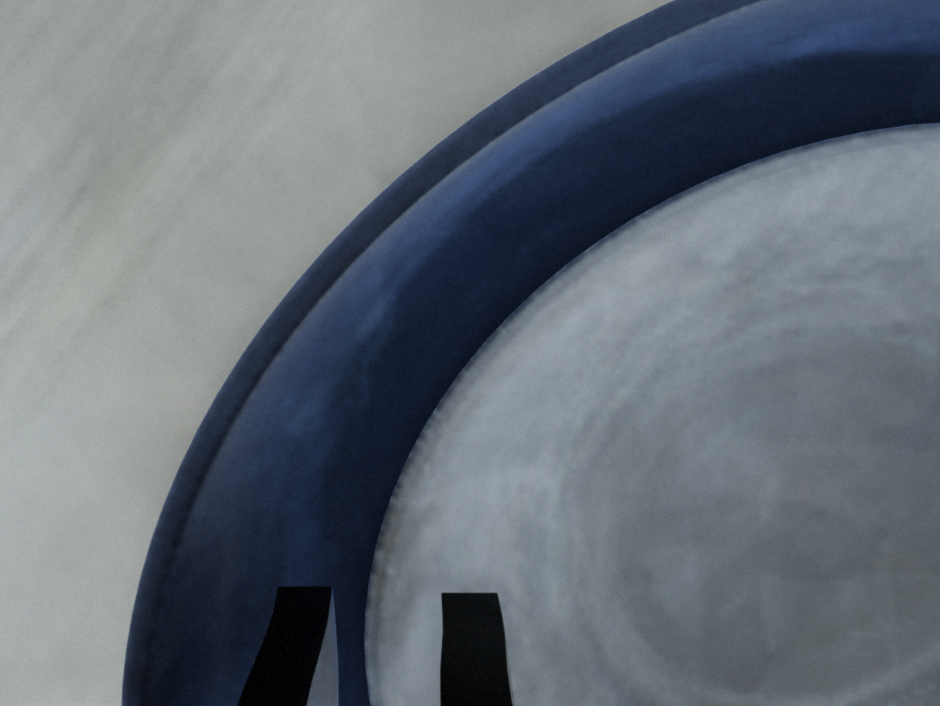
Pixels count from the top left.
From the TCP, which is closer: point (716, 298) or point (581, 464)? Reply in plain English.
Point (581, 464) sits closer.
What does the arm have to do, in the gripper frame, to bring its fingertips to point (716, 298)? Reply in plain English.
In the end effector's own frame, reaching point (716, 298) takes a move of 45 millimetres right, 41 millimetres up and 28 millimetres forward.
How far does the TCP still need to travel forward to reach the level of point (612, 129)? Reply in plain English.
Approximately 17 millimetres.
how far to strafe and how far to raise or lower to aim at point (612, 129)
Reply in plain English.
27 millimetres right and 64 millimetres up should do it.
